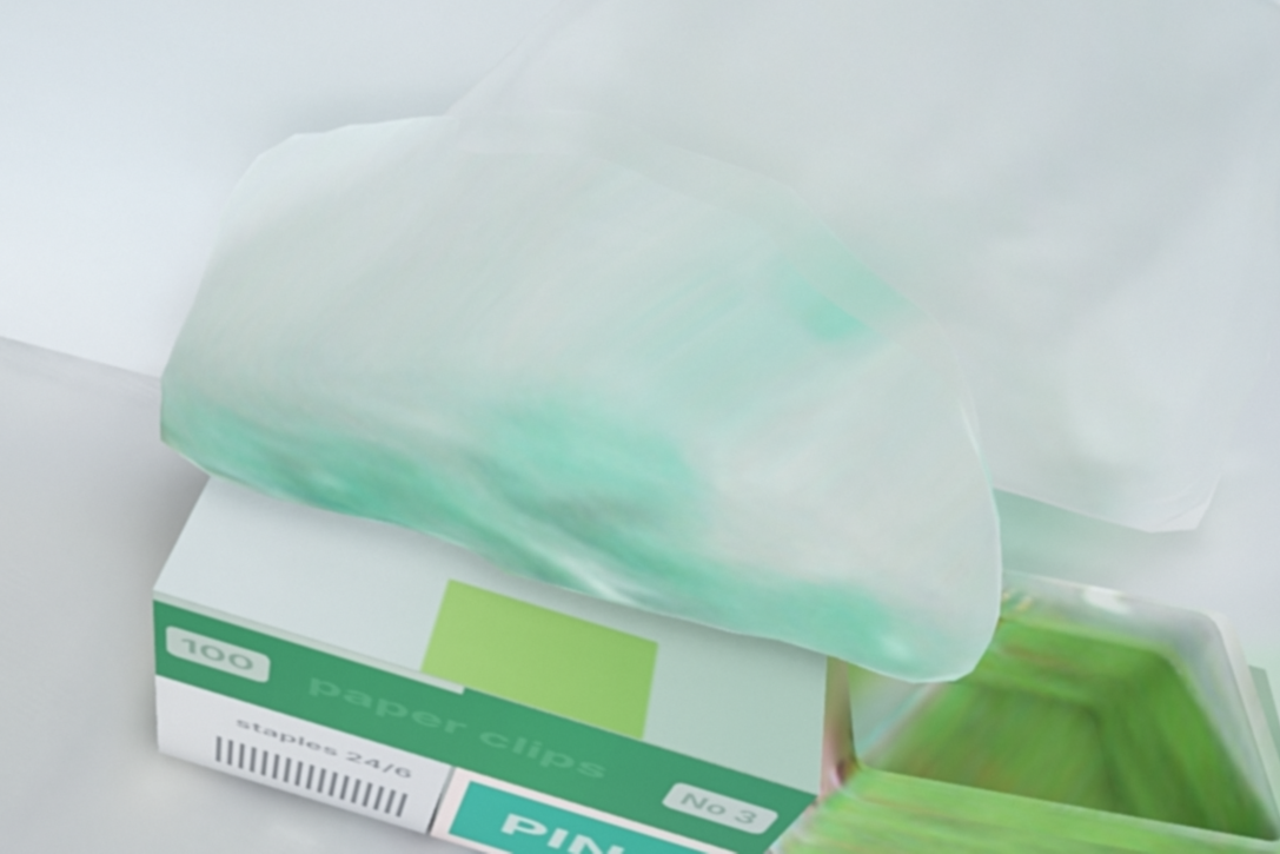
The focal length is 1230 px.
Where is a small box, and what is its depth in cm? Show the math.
Position in the image: (327, 755)
Opposite edges: (156, 713), (437, 799)
Size in the image = √((437 − 156)² + (799 − 713)²) = 294 px
Physical size ≈ 8.8 cm
Distance from the camera = focal length × physical size ÷ size in the image = 1230 × 8.8 ÷ 294 = 36.8 cm
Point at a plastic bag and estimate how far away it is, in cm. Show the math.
Position in the image: (932, 236)
Opposite edges: (379, 122), (1266, 363)
Size in the image = √((1266 − 379)² + (363 − 122)²) = 919 px
Physical size ≈ 25.7 cm
Distance from the camera = focal length × physical size ÷ size in the image = 1230 × 25.7 ÷ 919 = 34.4 cm
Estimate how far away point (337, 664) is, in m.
0.325
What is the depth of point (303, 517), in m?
0.342
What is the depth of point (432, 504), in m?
0.312
